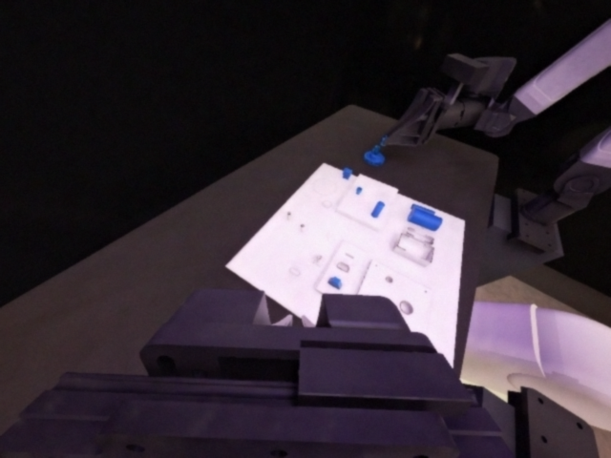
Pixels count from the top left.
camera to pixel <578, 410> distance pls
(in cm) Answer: 29.1 cm
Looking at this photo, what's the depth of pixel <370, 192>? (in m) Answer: 0.444 m
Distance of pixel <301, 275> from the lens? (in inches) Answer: 12.7 in
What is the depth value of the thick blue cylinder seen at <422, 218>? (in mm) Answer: 385 mm
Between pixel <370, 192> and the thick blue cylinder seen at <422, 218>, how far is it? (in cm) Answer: 12.7 cm
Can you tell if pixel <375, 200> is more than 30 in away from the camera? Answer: no
